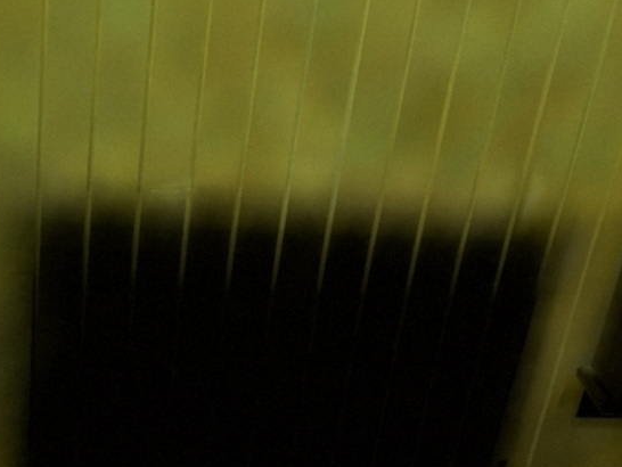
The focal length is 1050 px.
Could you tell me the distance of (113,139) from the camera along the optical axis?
5.543 feet

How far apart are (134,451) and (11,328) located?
0.36 m

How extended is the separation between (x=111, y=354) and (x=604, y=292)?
928 mm

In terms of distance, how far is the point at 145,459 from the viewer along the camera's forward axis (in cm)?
201.5

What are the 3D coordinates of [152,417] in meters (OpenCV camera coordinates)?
(-0.300, 0.347, 1.970)

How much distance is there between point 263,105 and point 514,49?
1.391 feet

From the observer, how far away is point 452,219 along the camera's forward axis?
6.166ft

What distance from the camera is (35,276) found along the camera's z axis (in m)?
1.78

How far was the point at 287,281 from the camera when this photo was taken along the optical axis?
1880mm

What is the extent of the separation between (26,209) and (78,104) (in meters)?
0.21

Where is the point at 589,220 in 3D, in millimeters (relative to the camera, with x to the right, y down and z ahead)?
(502, -25, 1932)

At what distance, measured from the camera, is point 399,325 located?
1967 millimetres

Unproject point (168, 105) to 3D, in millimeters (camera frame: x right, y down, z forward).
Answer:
(-232, -208, 1679)

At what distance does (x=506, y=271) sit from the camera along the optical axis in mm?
1954

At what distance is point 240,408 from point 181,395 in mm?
119

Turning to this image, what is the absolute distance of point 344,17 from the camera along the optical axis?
1.66m

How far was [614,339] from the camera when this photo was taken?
6.603ft

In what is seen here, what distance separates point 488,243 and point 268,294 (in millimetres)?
408
